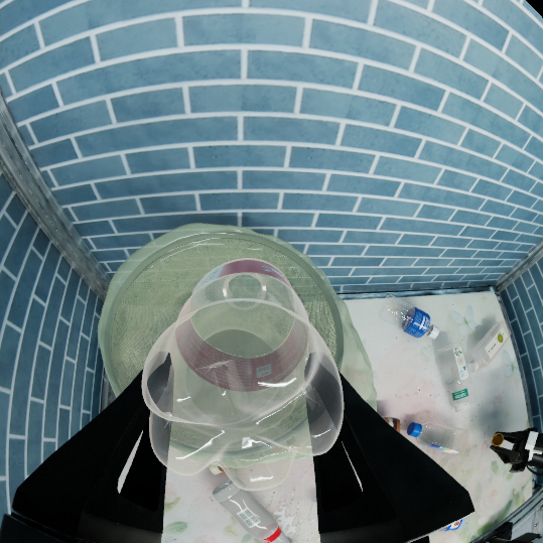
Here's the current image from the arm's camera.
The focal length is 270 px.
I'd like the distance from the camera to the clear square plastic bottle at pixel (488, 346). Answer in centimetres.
53 cm
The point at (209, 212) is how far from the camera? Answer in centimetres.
40 cm
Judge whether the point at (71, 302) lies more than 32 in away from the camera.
Nope
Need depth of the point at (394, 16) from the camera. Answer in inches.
7 in
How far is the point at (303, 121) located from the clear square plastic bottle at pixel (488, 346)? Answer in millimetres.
684 mm
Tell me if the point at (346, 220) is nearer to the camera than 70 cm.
Yep
